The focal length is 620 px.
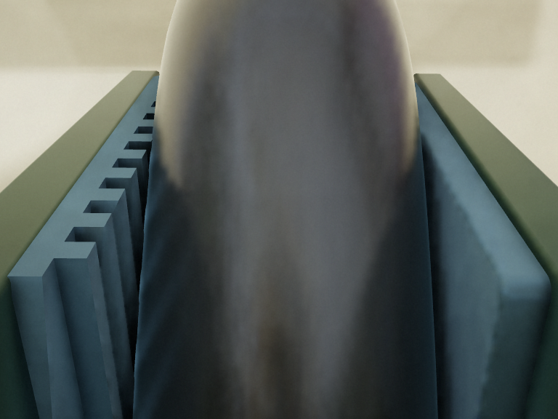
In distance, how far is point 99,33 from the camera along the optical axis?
0.606 ft

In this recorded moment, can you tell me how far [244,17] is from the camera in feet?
0.172

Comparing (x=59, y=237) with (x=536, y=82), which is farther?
(x=536, y=82)

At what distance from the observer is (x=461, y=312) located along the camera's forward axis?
45 mm

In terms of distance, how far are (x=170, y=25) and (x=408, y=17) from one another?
0.142 m

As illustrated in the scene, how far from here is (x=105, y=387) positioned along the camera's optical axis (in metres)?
0.043

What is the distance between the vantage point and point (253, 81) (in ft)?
0.161

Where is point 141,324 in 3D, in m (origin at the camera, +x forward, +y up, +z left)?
(0.050, -0.009, 0.011)

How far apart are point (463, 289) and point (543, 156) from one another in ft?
0.586

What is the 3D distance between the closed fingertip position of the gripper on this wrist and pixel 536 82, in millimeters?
145

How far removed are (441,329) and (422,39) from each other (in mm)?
156

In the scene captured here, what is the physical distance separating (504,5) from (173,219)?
0.172 meters

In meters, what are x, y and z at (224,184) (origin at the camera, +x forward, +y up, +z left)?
(0.046, 0.002, 0.004)

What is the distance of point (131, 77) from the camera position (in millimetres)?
75

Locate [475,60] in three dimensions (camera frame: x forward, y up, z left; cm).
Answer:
(19.4, 4.7, -6.2)

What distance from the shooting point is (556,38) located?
193mm

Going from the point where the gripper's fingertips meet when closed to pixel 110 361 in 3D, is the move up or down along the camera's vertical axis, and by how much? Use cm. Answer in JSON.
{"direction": "down", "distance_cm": 1.7}

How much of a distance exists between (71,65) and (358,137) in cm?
15.9

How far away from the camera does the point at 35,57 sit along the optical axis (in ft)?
0.609

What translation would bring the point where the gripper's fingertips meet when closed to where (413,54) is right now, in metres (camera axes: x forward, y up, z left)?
(0.109, 0.042, -0.041)

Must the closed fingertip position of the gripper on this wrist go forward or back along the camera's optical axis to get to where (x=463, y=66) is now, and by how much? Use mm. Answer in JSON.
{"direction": "forward", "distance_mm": 111}

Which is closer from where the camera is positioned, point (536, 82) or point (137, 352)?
point (137, 352)

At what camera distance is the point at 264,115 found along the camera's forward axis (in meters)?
0.048

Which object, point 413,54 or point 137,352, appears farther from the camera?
point 413,54

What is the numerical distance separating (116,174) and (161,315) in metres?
0.012
